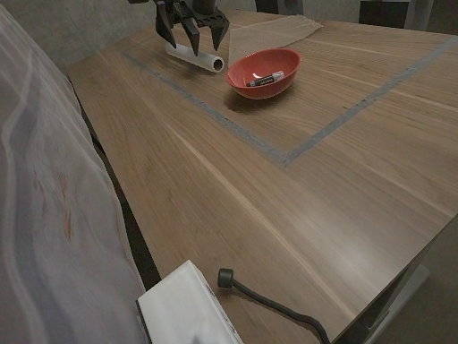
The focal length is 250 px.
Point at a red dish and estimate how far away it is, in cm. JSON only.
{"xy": [272, 61], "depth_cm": 58.8}
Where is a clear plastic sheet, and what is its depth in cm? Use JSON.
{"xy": [249, 40], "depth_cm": 78.5}
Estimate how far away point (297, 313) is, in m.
0.258
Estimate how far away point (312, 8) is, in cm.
182.9
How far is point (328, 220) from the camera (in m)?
0.322
